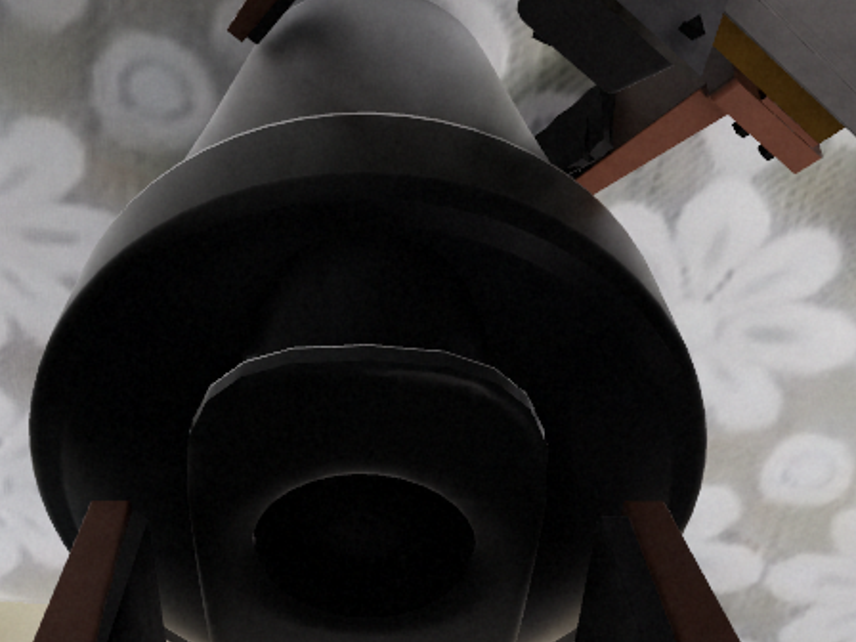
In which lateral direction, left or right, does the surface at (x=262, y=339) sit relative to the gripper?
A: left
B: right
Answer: A
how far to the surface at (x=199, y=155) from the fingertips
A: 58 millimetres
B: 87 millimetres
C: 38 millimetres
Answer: A
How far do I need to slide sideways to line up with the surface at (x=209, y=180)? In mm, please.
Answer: 20 millimetres to the left
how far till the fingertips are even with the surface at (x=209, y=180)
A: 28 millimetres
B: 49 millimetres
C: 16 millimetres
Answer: A
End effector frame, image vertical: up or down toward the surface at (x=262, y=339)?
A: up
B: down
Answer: A
